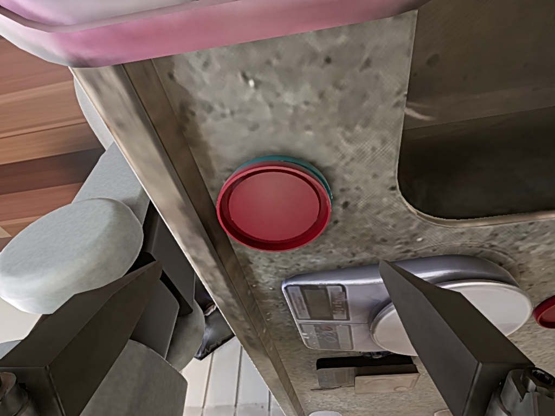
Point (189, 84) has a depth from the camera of 15.3 centimeters.
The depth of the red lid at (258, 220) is 20.4 centimeters.
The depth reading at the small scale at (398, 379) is 38.3 centimeters.
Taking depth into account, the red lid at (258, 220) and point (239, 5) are 14.2 centimeters apart.
